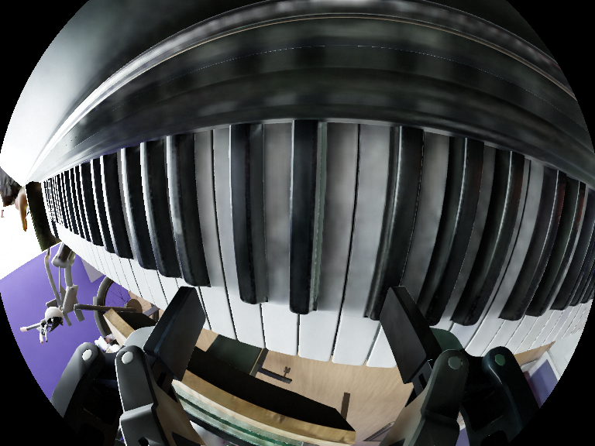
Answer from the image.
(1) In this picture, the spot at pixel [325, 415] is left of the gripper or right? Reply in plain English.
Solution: Right, that's it.
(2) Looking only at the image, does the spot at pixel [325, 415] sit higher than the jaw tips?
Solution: No.
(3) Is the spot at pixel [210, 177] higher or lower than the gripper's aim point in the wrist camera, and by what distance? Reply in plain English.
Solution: Roughly 5 cm up.
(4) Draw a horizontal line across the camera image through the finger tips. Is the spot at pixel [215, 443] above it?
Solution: No.
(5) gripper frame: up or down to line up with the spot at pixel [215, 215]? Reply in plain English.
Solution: It's up in the gripper's frame.
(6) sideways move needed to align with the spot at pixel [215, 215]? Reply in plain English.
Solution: Just about 4 cm to the left.
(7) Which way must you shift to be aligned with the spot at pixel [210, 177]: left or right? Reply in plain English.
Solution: That's left.
